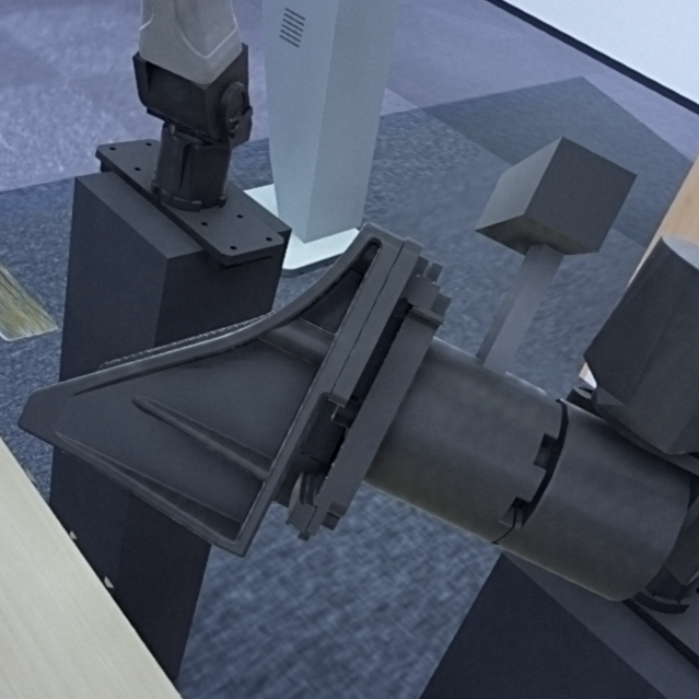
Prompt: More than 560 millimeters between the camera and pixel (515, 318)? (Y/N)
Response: N

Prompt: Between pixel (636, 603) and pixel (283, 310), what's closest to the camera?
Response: pixel (283, 310)

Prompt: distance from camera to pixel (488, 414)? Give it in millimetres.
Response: 276 millimeters

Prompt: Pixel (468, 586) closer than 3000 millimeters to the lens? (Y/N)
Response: Y

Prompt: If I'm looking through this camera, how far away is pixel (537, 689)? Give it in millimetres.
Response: 553 millimeters

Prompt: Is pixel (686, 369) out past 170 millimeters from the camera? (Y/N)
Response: Y

